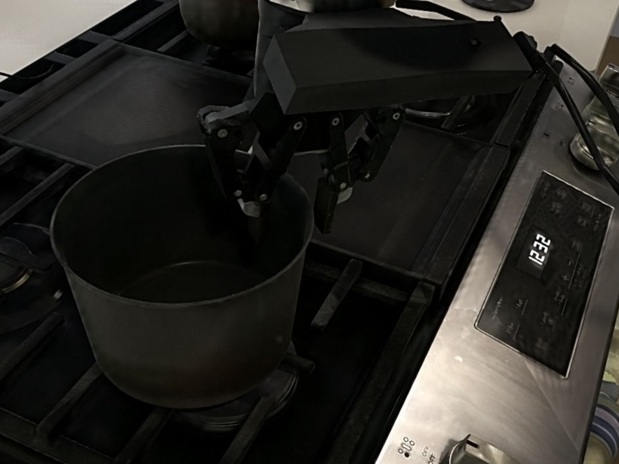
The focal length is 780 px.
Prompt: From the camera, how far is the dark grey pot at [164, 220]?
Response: About 60.9 centimeters.

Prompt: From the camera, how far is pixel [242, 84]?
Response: About 88.8 centimeters.

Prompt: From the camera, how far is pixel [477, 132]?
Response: About 90.0 centimeters.

